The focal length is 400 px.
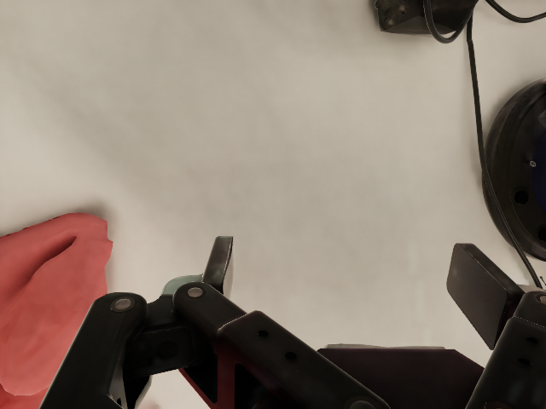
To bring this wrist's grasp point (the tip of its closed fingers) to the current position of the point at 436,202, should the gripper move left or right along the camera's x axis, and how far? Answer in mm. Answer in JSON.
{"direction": "right", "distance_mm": 104}

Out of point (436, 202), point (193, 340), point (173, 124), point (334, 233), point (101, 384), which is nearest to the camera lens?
point (101, 384)

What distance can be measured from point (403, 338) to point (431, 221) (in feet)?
0.312

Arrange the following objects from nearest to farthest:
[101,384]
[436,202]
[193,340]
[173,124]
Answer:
[101,384] → [193,340] → [173,124] → [436,202]

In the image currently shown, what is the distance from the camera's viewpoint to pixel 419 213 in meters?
0.319

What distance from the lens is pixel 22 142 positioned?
0.240 meters

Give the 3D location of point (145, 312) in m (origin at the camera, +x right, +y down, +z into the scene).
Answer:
(-0.034, 0.028, 0.107)

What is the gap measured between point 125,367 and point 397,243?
0.249 m

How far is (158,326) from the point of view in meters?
0.107

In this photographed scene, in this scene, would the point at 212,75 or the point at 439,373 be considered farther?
the point at 212,75

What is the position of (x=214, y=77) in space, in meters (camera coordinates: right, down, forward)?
(-0.039, -0.085, 0.270)

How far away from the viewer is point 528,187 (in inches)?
12.77

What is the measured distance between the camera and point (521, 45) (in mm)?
340

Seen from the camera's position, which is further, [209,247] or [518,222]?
[518,222]

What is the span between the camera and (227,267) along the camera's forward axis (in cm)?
13.2

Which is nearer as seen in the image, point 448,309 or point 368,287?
point 368,287

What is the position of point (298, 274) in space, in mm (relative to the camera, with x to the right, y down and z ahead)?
(18, 51, 293)

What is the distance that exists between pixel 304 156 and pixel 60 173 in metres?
0.159

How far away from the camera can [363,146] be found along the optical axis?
0.994ft

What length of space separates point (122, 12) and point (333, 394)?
259mm

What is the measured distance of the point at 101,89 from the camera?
0.251 meters

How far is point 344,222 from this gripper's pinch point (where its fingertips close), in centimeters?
13.2

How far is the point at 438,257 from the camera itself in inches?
12.83

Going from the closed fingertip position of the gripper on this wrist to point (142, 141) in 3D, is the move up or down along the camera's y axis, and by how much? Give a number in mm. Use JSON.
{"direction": "up", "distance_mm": 59}

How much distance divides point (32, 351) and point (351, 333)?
0.697 feet

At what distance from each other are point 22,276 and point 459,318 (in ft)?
1.038

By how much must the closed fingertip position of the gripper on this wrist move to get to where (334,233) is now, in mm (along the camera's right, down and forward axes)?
(19, 4, 127)
